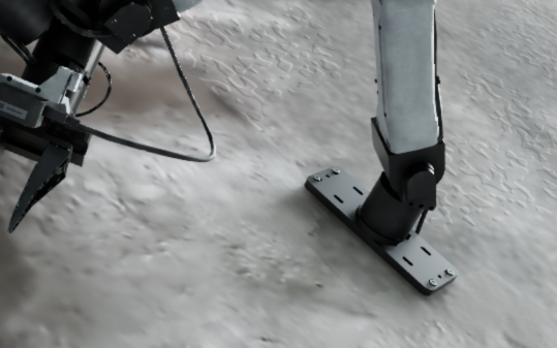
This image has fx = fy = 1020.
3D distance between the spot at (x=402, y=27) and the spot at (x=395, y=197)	22.9 cm
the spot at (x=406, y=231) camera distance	115.3 cm
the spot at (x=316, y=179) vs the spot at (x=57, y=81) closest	the spot at (x=57, y=81)
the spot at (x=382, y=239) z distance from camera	114.6 cm
